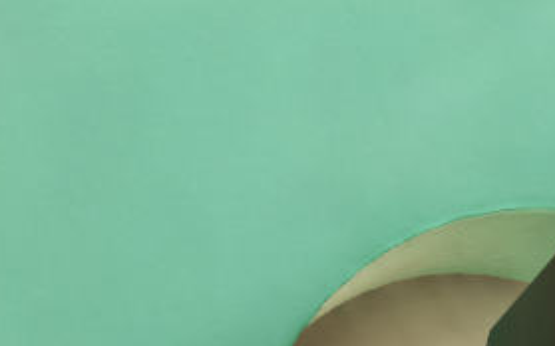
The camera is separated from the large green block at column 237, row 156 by 5.4 inches.
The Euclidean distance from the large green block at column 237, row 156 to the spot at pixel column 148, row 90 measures 0.6 inches.
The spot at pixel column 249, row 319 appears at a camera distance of 5.2 inches.
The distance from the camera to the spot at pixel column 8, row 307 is 5.0 inches.
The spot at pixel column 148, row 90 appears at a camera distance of 5.5 inches.
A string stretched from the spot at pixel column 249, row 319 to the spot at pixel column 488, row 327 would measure 2.2 inches.
